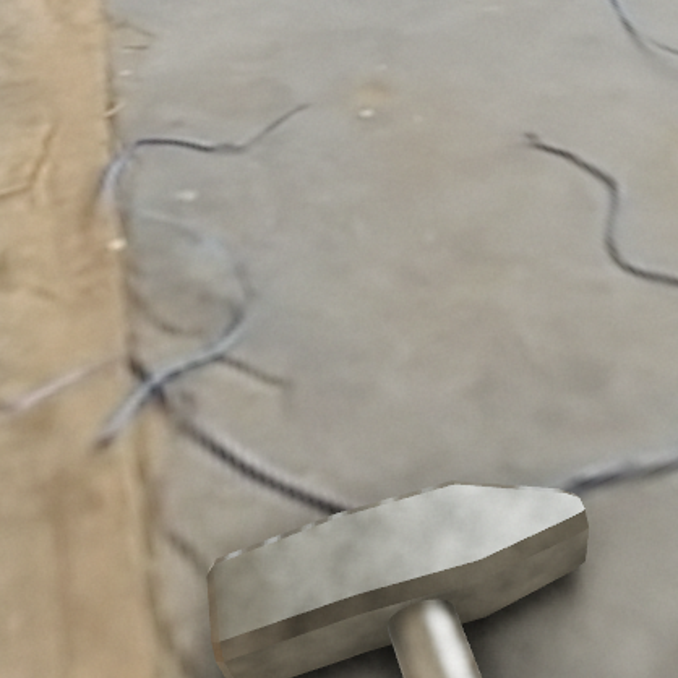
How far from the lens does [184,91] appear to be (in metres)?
0.39

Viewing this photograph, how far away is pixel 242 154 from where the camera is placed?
1.149 ft

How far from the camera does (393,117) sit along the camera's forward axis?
355 millimetres

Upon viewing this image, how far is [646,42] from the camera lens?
37.0 cm

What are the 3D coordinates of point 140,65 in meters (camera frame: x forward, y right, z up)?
(0.408, -0.092, 0.131)

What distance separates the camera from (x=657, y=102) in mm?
339

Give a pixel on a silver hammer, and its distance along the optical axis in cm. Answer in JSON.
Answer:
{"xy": [464, 555], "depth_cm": 19.7}

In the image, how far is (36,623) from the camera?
232mm

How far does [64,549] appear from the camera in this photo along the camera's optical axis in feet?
0.80

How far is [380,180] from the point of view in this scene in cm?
32.8

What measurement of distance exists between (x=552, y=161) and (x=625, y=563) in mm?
164

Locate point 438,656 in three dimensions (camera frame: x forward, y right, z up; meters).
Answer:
(0.189, 0.022, -0.065)
